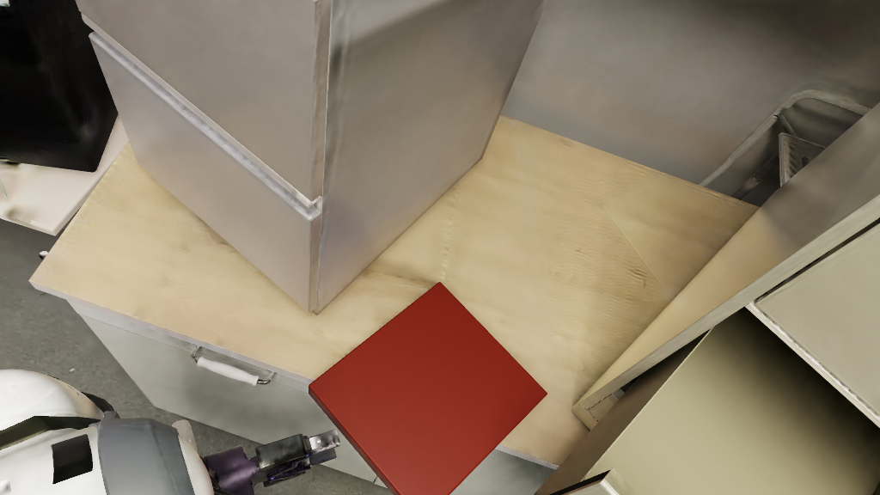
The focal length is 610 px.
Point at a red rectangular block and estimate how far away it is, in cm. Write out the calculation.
Position in the image: (443, 384)
Edges: (360, 455), (497, 340)
Apparent size = sqrt((497 - 360)**2 + (455 - 340)**2) = 179 px
True size ~ 27.0 cm
Depth = focal length * true size / apparent size = 610 * 27.0 / 179 = 92.0 cm
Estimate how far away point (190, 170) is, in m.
0.851
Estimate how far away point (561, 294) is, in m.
1.075
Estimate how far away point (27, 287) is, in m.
1.781
